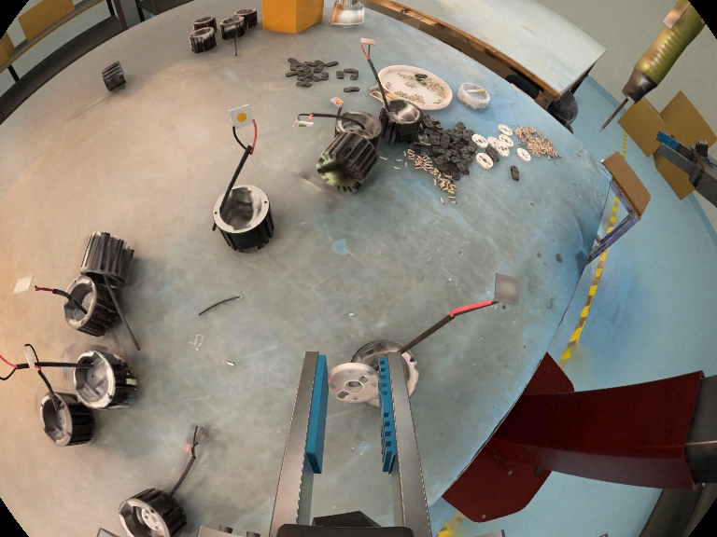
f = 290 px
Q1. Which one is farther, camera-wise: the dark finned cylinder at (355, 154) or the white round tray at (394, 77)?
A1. white round tray

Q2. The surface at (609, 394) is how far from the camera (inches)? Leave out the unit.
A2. 13.5

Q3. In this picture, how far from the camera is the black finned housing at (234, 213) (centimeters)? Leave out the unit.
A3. 25.2

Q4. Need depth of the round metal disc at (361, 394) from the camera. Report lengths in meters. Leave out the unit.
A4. 0.130

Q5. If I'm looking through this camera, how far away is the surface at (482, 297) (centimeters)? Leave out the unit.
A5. 26.8

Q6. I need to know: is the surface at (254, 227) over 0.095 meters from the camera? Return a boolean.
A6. true

